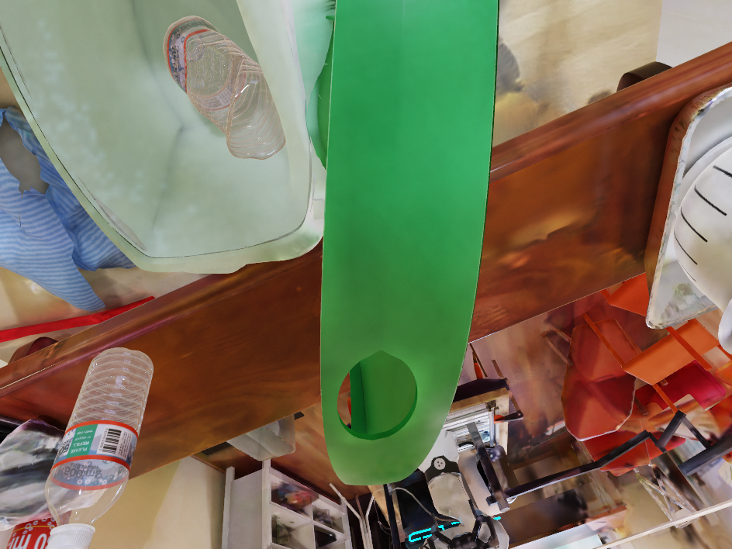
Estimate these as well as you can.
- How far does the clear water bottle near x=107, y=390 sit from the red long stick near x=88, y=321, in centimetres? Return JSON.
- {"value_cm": 25.3}
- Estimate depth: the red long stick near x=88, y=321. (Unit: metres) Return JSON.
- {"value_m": 0.623}
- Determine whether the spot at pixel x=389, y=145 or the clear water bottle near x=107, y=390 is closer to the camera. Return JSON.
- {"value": "spot at pixel x=389, y=145"}
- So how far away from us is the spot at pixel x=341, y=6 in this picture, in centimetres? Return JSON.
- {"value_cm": 6.6}
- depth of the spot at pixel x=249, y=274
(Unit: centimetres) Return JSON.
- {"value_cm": 45.0}
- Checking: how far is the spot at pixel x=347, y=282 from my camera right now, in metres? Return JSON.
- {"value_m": 0.087}
